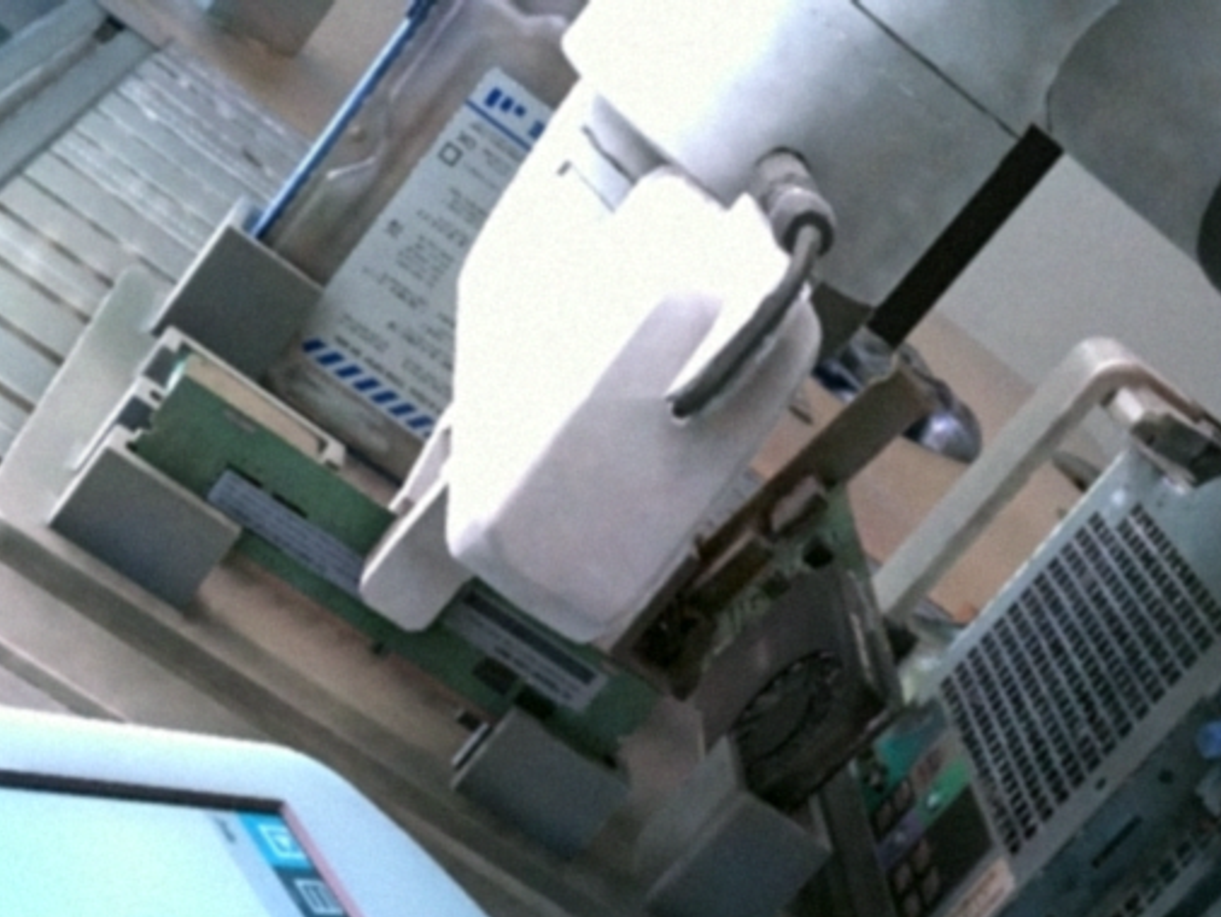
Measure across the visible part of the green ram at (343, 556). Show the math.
True span ≈ 13.0 cm
Endpoints: (154, 429), (622, 743)
Apparent span = √((622 - 154)² + (743 - 429)²) = 564 px
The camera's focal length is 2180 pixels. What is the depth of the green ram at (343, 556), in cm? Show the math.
Distance = focal length × true span / apparent span = 2180 × 13.0 / 564 = 50.2 cm
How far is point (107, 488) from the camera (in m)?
0.479
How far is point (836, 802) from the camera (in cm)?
66.0
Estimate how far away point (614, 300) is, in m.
0.397
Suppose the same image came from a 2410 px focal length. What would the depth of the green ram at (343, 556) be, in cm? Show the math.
Distance = focal length × true span / apparent span = 2410 × 13.0 / 564 = 55.5 cm
